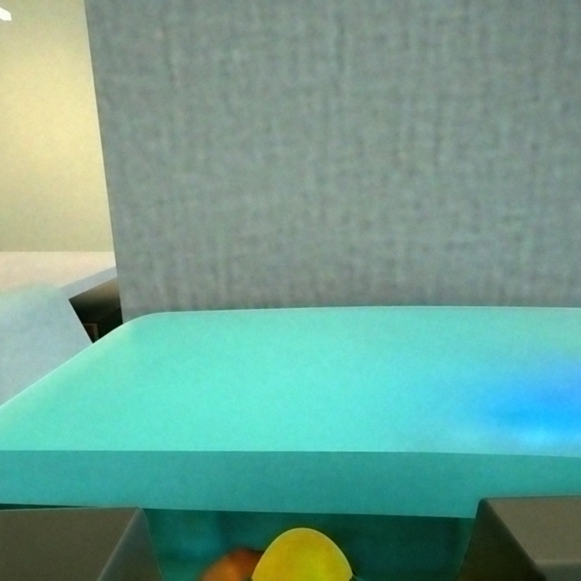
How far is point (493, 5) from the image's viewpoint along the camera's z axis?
139 mm

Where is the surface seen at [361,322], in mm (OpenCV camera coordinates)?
(22, 10, 122)

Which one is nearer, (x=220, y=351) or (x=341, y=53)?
(x=220, y=351)

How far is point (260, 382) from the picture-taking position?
0.087 metres

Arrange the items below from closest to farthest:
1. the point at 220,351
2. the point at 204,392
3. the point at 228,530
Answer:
1. the point at 204,392
2. the point at 220,351
3. the point at 228,530

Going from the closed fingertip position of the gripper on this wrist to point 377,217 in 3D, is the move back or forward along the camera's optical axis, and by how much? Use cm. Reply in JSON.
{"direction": "forward", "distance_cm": 2.6}

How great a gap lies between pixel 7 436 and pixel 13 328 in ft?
0.743

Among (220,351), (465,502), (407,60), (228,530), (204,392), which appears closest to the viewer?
(465,502)

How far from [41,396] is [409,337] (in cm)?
9.0

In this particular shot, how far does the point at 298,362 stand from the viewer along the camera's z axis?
3.78 inches

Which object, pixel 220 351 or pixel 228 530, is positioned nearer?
pixel 220 351

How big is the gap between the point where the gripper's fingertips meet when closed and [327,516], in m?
0.041

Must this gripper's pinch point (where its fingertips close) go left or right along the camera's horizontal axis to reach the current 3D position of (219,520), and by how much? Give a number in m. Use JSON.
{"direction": "left", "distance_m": 0.034}

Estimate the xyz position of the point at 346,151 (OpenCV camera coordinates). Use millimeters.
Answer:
(22, -54, 153)

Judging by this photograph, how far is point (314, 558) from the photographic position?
0.125m

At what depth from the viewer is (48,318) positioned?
0.292 metres

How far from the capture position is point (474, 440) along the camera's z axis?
2.50 inches

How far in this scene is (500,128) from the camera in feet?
0.489

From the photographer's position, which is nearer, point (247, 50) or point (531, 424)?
point (531, 424)

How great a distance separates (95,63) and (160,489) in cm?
15.3

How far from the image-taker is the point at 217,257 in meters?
0.166

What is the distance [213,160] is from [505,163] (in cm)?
11.4

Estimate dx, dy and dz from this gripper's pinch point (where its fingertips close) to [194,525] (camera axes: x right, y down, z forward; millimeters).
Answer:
(-46, 6, 46)

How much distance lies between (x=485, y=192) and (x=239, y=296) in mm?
107

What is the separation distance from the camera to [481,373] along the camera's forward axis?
0.086 m

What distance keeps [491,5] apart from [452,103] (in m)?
0.033

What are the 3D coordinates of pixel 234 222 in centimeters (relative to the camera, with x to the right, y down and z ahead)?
(-2.3, -2.8, 16.2)
